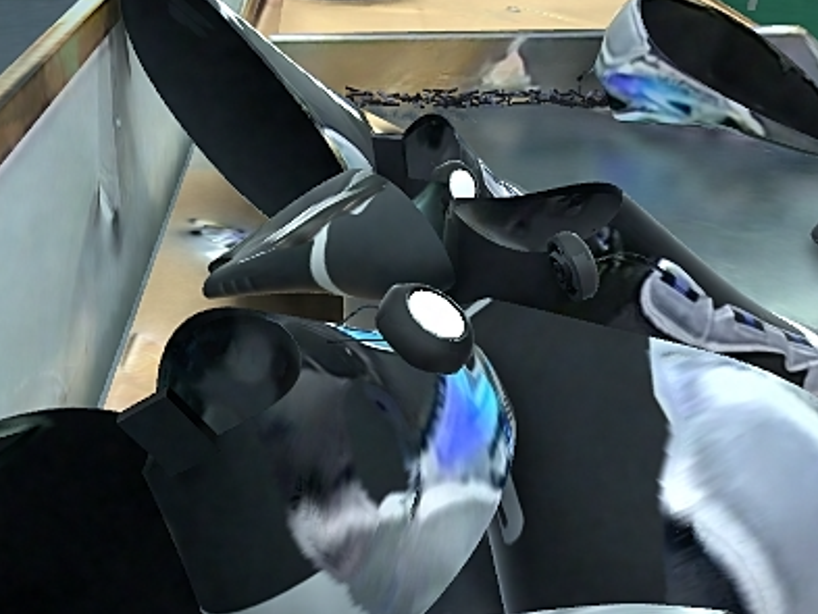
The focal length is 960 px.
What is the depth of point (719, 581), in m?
0.306
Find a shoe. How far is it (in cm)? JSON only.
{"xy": [196, 38], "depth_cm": 70.5}
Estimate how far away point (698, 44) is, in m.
0.909
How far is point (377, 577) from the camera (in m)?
0.287
